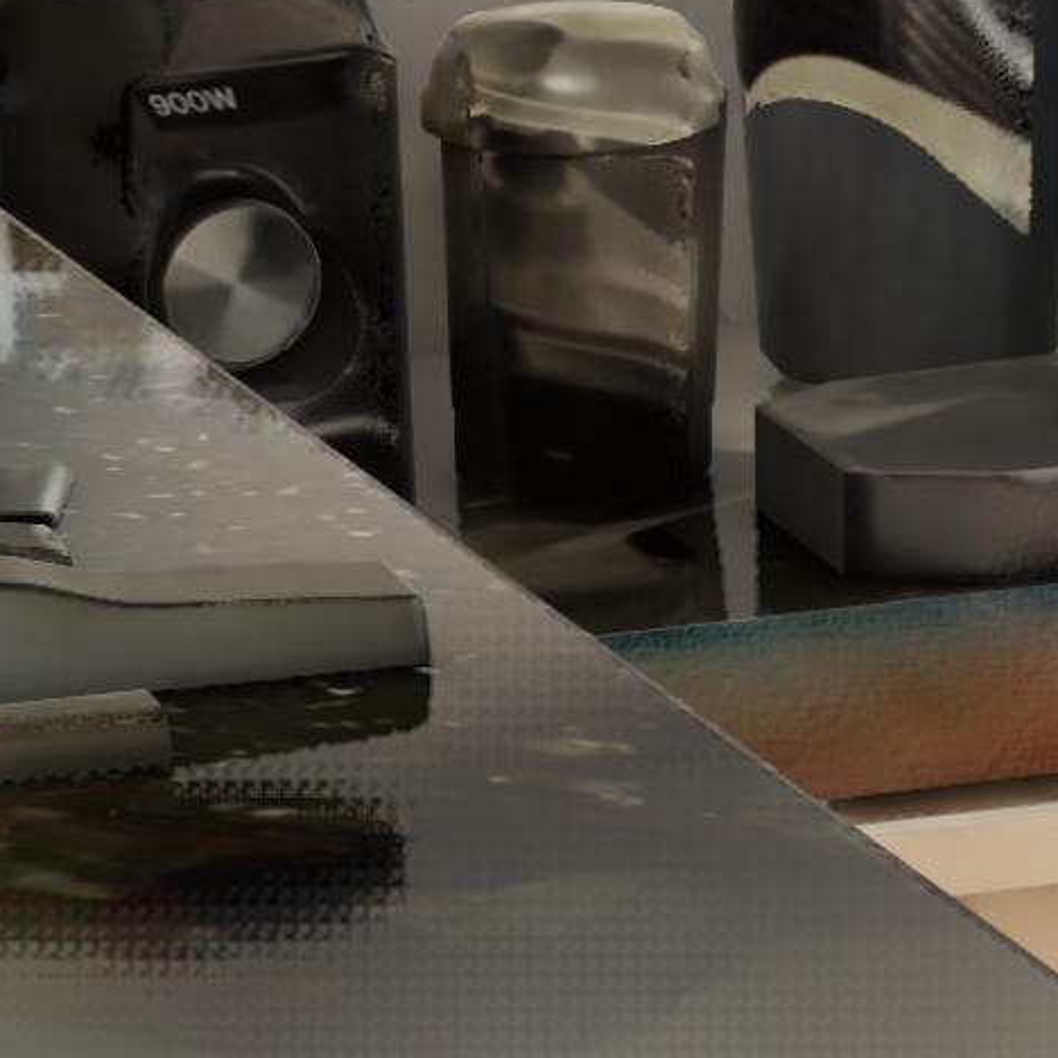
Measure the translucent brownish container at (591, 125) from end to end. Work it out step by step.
Actual size: about 17.6 cm
Opposite edges: (574, 0), (574, 499)
Size in pixels = 499 - 0 = 499 px
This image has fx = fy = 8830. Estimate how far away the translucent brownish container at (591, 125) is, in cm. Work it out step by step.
Distance = focal length * actual size / size in pixels = 8830 * 17.6 / 499 = 311.4 cm
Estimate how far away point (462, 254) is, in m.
3.102
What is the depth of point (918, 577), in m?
2.967
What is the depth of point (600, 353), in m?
3.082
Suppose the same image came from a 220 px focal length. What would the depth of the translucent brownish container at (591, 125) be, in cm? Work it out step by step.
Distance = focal length * actual size / size in pixels = 220 * 17.6 / 499 = 7.8 cm
